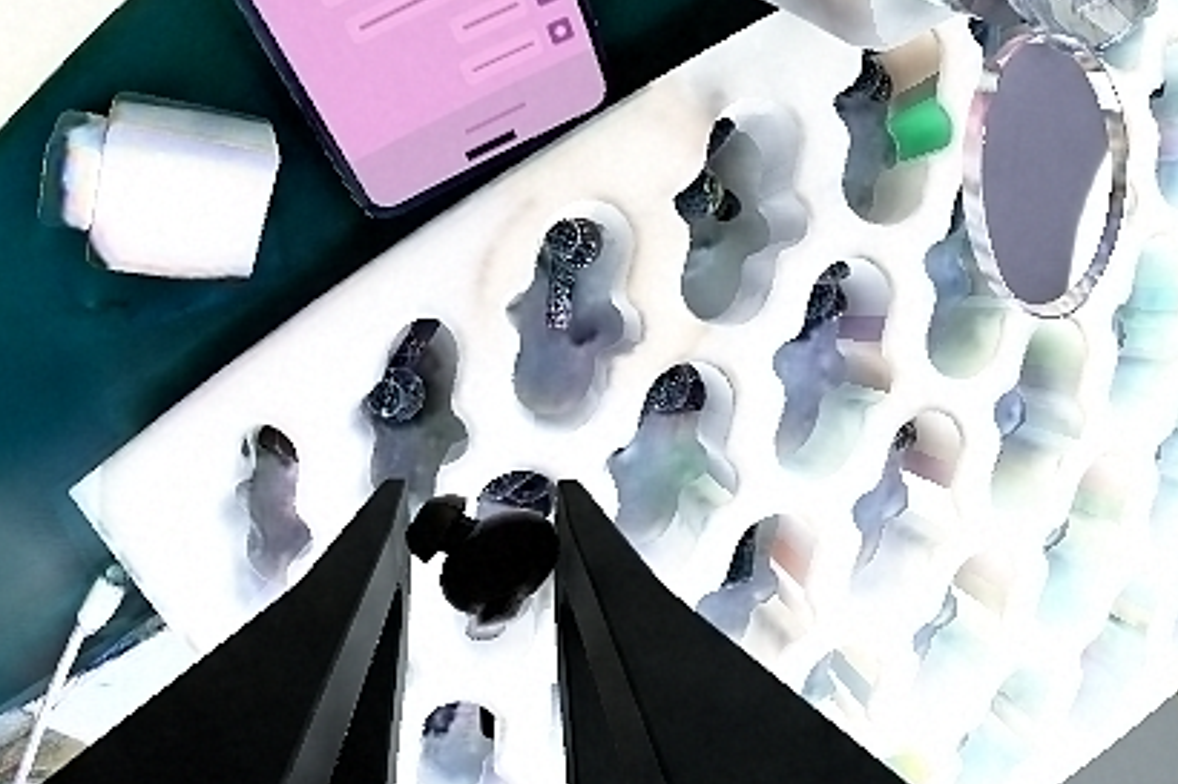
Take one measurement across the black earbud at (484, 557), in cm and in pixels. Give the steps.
Physical size ≈ 1.9 cm
Edge pixels: (422, 506), (531, 596)
Size in the image = √((531 - 422)² + (596 - 506)²) = 141 px
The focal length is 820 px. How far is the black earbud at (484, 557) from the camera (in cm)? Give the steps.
Depth = focal length × physical size / size in the image = 820 × 1.9 / 141 = 11.0 cm
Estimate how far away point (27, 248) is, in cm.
19.1
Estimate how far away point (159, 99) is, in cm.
17.3
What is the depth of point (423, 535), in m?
0.109
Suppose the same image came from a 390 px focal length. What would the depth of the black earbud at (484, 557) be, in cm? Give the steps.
Depth = focal length × physical size / size in the image = 390 × 1.9 / 141 = 5.3 cm
